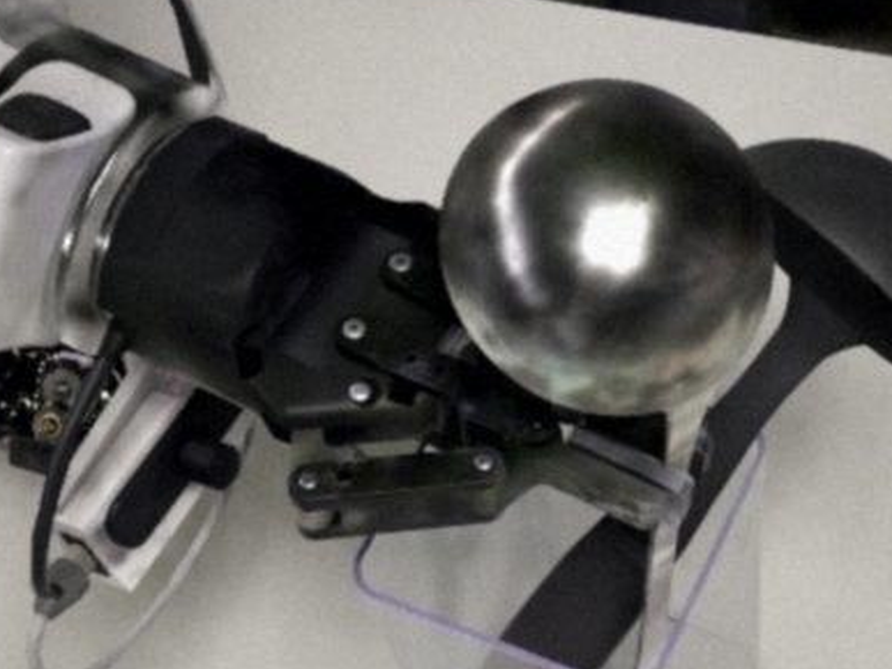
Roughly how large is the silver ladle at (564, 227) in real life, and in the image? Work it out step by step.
Actual span ≈ 8.8 cm
Edge pixels: (451, 171), (760, 325)
Span in the image = √((760 - 451)² + (325 - 171)²) = 345 px
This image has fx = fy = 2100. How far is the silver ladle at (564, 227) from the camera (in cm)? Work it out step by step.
Distance = focal length × actual span / span in the image = 2100 × 8.8 / 345 = 53.6 cm
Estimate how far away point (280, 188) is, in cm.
59.1
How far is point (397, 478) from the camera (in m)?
0.57
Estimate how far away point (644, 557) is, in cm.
70.0
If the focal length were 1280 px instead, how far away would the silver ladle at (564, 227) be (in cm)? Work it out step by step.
Distance = focal length × actual span / span in the image = 1280 × 8.8 / 345 = 32.6 cm
